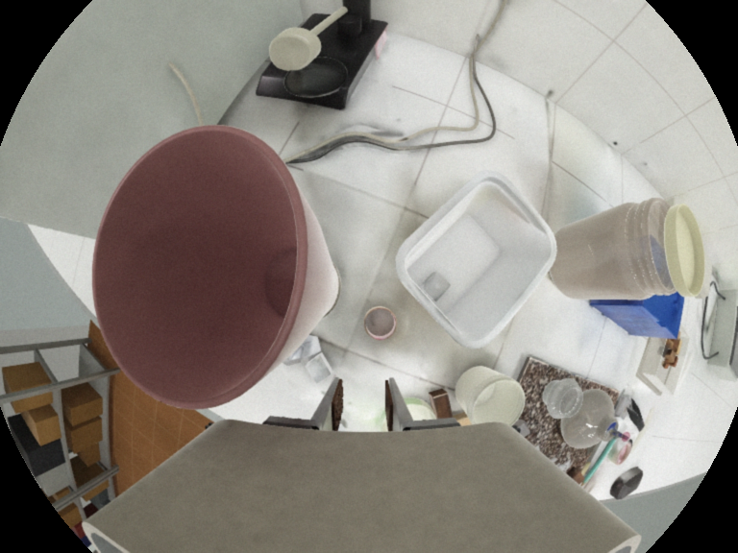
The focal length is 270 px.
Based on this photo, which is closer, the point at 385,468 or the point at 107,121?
the point at 385,468

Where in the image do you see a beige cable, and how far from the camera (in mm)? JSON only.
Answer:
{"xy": [313, 148], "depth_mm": 269}

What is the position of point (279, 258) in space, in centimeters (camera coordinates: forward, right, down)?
(24.5, -8.5, -1.7)

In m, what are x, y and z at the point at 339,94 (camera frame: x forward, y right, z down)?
(0.258, -0.033, -0.208)

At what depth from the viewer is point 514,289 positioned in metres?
0.198

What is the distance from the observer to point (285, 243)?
0.225 metres

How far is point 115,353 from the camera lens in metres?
0.065

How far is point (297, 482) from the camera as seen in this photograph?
62 mm

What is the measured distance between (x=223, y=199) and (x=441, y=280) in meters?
0.200

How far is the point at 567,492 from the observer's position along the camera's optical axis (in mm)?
43

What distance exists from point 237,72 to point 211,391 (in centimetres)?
35.6

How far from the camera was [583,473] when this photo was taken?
0.241 meters

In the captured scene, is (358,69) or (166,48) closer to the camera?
(166,48)

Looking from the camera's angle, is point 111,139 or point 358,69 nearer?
point 111,139

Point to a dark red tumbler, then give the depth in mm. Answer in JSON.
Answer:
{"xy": [205, 334], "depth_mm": 127}

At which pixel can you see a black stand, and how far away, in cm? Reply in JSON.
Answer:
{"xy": [299, 72], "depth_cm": 24.5}

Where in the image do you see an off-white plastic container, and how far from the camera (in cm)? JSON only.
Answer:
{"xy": [486, 400], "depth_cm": 25.7}

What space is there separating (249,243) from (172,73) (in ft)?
0.663

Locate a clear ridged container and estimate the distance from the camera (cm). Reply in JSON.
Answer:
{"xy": [570, 396], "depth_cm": 23.1}

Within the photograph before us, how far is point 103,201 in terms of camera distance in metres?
0.153

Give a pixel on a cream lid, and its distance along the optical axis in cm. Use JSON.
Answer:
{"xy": [670, 246], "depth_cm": 11.5}

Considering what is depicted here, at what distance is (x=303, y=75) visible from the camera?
24.5cm

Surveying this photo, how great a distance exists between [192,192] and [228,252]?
0.068 m
